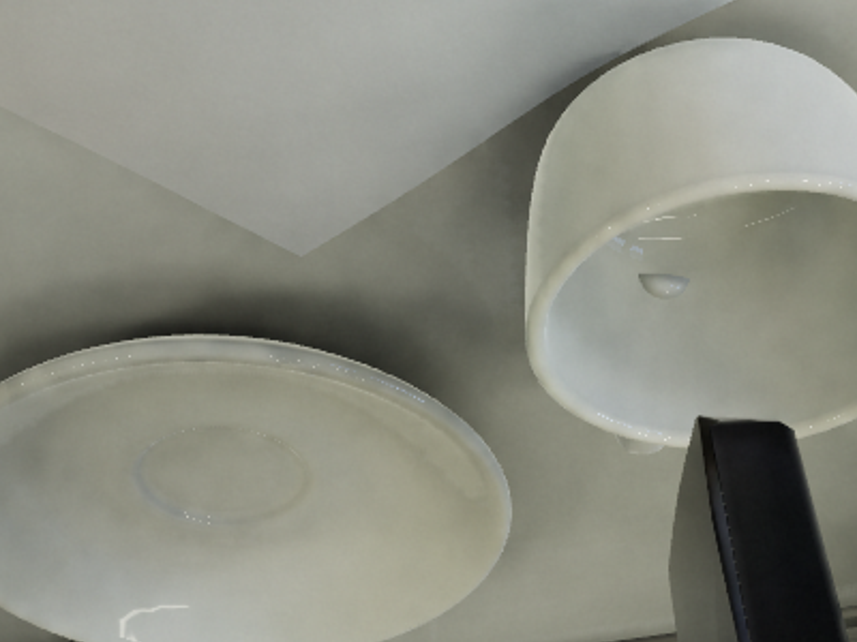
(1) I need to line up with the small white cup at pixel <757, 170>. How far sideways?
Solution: right: 5.5 cm
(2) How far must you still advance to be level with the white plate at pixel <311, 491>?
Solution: around 10.6 cm
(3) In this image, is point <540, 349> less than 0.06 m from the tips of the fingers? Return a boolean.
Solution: false
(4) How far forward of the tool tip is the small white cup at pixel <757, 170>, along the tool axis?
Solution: around 6.6 cm
